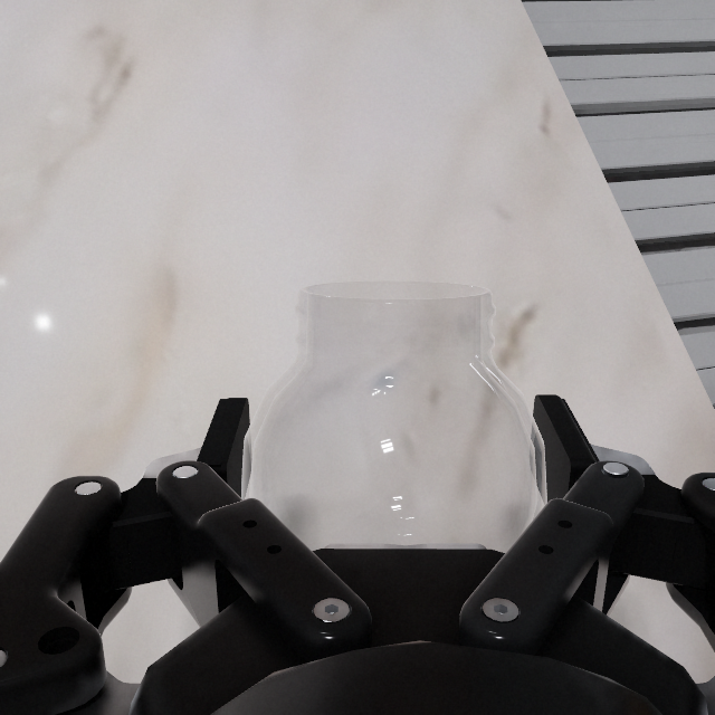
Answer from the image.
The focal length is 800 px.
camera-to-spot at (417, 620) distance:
128 millimetres.
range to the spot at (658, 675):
117 millimetres.
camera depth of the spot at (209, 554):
145 millimetres.
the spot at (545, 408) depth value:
198 millimetres.
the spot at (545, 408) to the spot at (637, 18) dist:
366 millimetres.
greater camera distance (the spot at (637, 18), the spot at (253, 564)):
The spot at (637, 18).
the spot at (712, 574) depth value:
161 millimetres.
